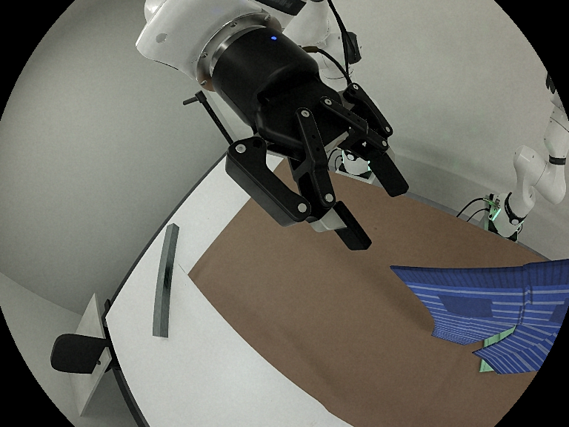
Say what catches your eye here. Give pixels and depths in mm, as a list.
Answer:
- trousers (464, 321): 188 mm

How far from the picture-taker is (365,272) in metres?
0.619

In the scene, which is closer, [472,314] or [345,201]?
[472,314]

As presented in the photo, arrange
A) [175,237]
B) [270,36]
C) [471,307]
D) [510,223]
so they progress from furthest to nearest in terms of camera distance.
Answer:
1. [175,237]
2. [510,223]
3. [471,307]
4. [270,36]

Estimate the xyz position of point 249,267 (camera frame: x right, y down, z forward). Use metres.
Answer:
(-0.139, 0.212, 0.785)

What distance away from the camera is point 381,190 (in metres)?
0.764

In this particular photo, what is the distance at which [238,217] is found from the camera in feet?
3.139

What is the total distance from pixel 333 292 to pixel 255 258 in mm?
337

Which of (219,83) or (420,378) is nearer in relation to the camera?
(219,83)

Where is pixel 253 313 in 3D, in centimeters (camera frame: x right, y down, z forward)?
(-11.0, 35.8, 67.0)

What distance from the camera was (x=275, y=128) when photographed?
12.1 centimetres

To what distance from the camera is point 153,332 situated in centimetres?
69.2

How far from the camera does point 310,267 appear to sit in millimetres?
700

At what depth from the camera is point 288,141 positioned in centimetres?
12.4

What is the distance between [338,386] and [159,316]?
30.62 inches

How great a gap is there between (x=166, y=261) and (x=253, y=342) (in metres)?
0.606

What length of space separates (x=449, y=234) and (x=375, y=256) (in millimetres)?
292

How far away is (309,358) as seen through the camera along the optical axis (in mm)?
524
